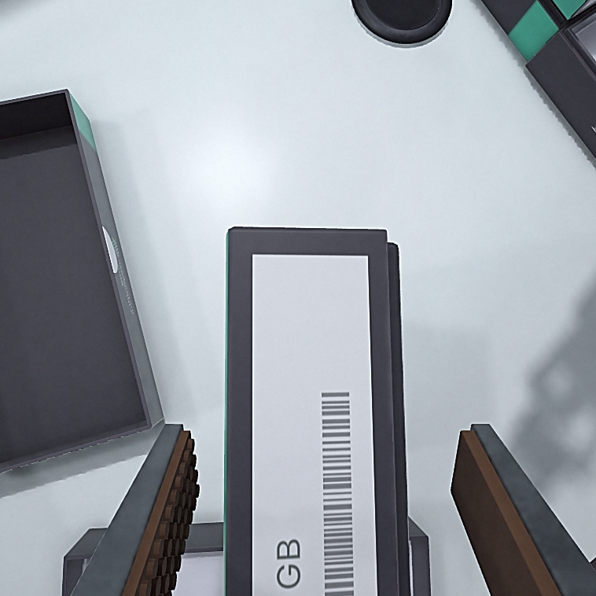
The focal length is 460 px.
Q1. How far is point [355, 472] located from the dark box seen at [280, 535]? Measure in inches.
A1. 0.8 in

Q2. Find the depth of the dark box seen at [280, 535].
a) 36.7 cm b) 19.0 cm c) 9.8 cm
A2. c

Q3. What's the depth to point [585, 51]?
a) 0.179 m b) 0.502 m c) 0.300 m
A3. c

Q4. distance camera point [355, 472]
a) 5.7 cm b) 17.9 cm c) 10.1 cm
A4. c

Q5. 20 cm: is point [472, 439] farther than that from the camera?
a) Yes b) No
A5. b

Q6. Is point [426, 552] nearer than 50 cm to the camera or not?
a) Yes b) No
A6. a

